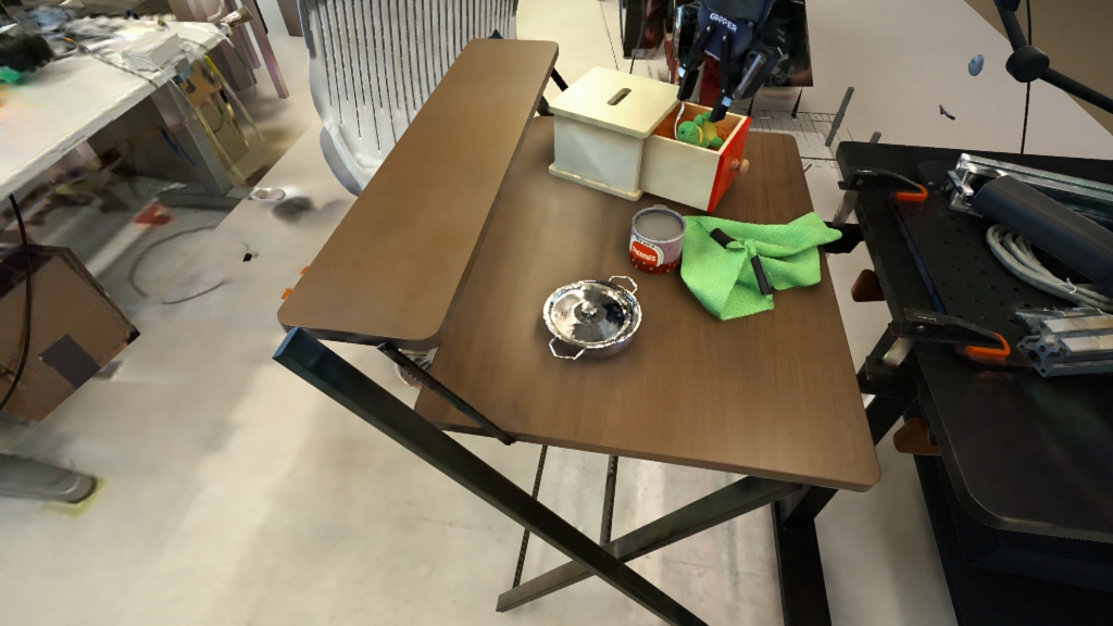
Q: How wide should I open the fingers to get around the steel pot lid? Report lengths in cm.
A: 9.8 centimetres
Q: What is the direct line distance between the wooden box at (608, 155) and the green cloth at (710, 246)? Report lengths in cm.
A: 20.1 centimetres
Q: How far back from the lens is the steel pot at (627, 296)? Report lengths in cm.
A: 60.9 centimetres
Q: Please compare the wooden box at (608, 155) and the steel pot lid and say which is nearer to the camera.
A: The steel pot lid
